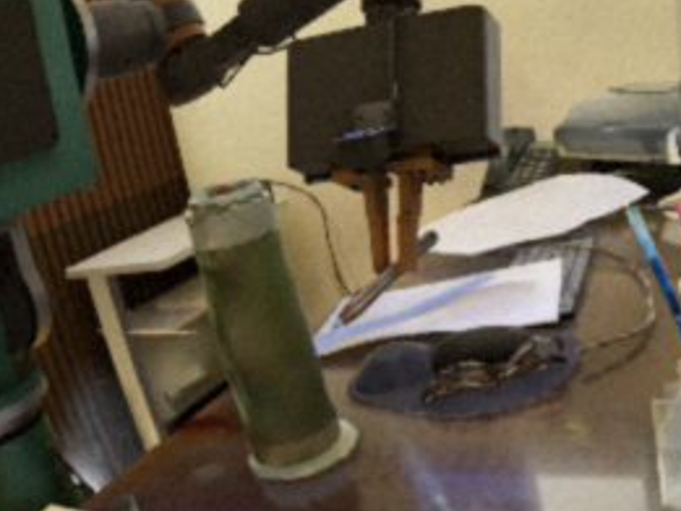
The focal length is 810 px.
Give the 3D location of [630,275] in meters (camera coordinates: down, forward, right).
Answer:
(0.023, 0.920, 0.343)

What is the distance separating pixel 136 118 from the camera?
7.005ft

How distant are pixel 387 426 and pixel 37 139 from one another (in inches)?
16.38

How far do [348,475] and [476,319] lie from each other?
296 millimetres

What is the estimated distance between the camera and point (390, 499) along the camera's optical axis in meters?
0.590

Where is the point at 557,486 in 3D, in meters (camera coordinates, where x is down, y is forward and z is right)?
(0.165, 0.544, 0.150)

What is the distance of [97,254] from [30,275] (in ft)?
4.158

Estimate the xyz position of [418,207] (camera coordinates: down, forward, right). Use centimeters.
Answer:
(-3.1, 51.3, 4.9)

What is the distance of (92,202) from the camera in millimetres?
2003

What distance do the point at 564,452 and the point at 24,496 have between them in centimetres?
50.7

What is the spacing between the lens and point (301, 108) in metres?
0.531

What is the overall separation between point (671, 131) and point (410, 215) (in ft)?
2.546

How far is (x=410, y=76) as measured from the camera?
0.495m

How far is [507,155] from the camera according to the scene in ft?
4.898

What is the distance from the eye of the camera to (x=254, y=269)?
63.2 cm

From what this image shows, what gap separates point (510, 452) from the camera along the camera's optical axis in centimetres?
60.8

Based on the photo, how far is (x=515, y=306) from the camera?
2.895 ft

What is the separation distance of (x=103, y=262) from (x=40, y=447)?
1.159m
